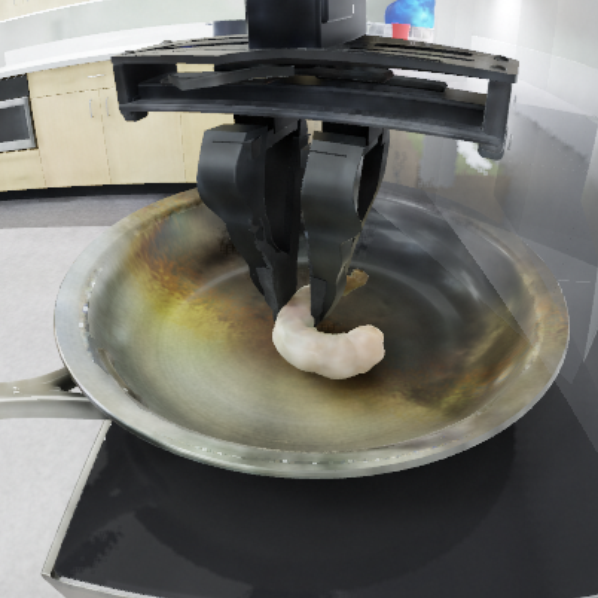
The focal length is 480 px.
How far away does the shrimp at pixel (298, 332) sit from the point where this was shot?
The shrimp at pixel (298, 332) sits about 0.192 m away.
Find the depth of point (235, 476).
0.158 m or so.
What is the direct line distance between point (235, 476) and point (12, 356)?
~1.631 m
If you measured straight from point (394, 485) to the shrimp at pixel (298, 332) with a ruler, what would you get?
~0.071 m
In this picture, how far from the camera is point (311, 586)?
Close to 0.124 m.
